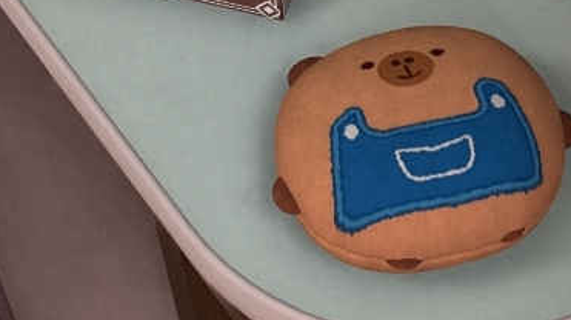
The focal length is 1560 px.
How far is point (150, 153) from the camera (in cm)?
34.0
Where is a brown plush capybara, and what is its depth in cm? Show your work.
Location: (379, 110)
Edges: (274, 150), (564, 150)
Span in pixels = 564 - 274 = 290 px
True span: about 5.7 cm
Distance from the camera = focal length * true span / span in pixels = 1560 * 5.7 / 290 = 30.7 cm
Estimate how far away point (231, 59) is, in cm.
35.4
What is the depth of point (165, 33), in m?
0.359
